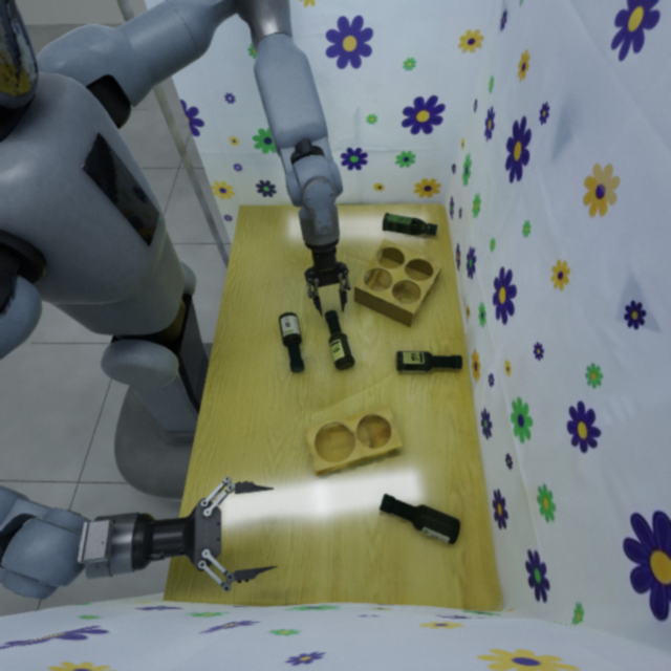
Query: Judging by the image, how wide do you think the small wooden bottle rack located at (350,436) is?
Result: around 0.097 m
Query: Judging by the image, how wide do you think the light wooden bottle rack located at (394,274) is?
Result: around 0.172 m
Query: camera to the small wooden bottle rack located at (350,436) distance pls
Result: around 0.841 m
